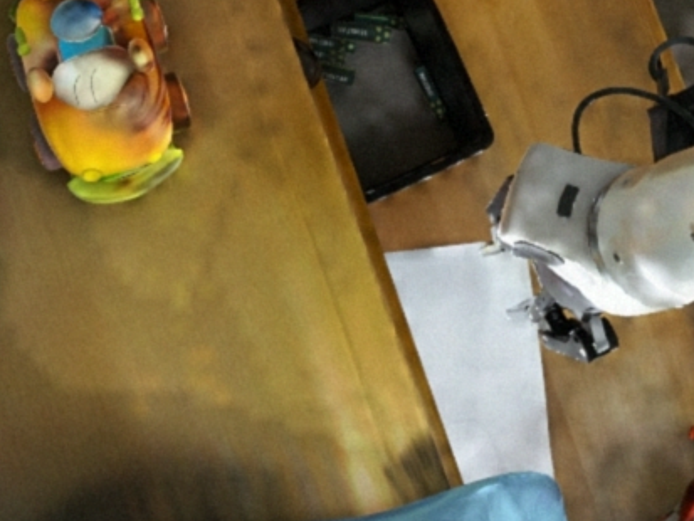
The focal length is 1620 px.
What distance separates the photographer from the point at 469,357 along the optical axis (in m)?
1.299

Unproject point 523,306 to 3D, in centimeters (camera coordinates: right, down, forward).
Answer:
(12.7, 3.3, 116.1)

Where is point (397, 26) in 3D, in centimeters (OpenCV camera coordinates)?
(4.1, -19.1, 132.5)

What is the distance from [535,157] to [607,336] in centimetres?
17.3

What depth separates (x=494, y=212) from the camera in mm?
1133

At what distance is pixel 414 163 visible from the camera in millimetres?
1316

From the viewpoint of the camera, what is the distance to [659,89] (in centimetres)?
105.5

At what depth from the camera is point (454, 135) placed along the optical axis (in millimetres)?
1327

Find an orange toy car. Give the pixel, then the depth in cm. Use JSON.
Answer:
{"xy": [94, 34], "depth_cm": 86.7}

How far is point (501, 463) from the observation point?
4.219ft

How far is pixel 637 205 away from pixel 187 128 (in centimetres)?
25.7

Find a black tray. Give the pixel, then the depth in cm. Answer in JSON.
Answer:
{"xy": [402, 142], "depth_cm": 131.8}

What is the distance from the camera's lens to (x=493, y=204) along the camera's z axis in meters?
1.130

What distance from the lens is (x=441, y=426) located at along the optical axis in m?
0.938
